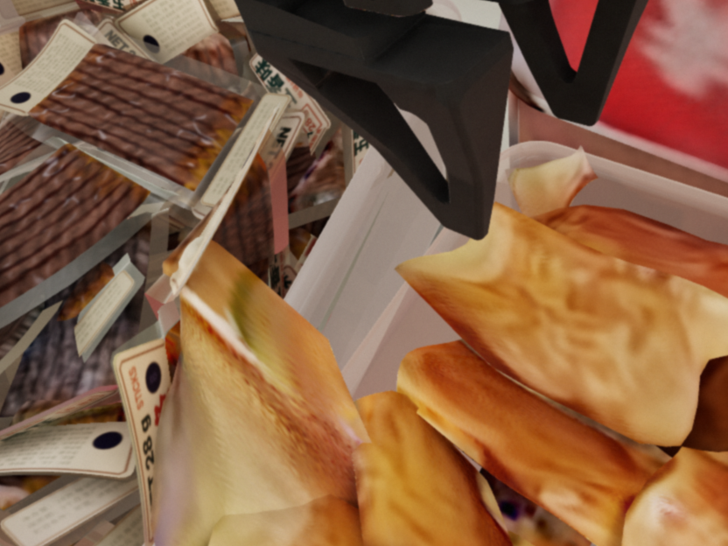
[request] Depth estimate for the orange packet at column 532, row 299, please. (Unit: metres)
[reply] 0.313 meters
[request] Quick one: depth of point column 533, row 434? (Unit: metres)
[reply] 0.293 meters
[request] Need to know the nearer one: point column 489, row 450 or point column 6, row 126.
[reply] Point column 489, row 450
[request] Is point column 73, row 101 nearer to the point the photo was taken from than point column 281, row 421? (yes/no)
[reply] No
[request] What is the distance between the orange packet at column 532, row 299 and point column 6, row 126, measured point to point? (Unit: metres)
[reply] 0.293 meters
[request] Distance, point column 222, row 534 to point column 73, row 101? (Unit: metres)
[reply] 0.246 meters
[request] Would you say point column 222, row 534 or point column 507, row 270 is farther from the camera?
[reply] Point column 507, row 270
